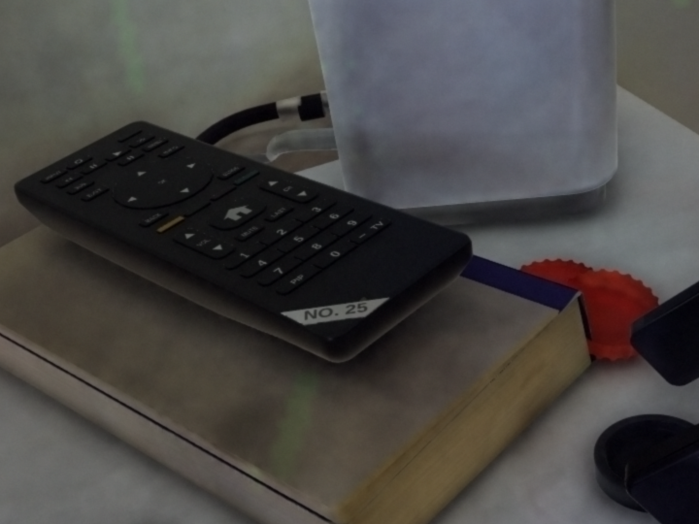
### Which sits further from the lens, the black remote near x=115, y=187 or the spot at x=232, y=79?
the spot at x=232, y=79

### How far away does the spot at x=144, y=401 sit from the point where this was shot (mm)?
302 millimeters

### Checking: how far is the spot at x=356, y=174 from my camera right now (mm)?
402 millimeters

